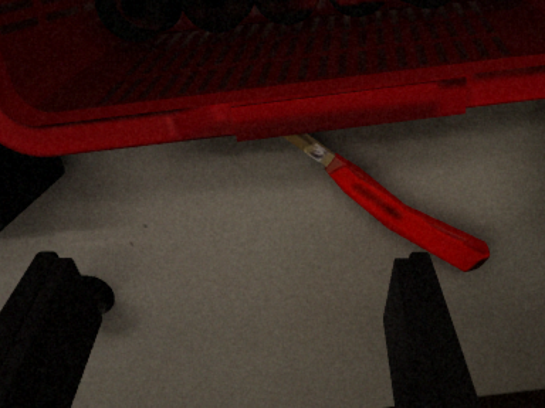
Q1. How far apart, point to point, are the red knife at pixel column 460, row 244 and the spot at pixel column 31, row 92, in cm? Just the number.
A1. 22.5

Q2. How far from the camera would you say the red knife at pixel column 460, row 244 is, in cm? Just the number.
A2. 27.2

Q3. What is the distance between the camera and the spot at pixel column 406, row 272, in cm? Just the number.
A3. 9.3

